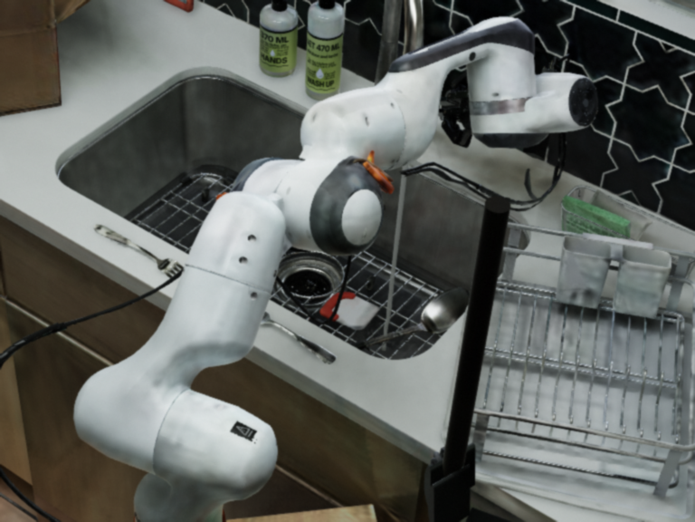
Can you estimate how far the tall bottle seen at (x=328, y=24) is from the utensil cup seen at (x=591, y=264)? 0.65 metres
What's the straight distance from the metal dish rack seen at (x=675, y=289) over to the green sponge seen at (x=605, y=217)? 0.17 metres
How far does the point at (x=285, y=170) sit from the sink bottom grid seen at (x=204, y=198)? 0.91 metres
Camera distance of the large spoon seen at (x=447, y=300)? 2.43 metres
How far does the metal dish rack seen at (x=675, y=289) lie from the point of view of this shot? 2.11 metres
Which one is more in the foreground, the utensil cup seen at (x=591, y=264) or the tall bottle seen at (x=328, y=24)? the utensil cup
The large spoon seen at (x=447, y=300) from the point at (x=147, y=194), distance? 0.59 metres
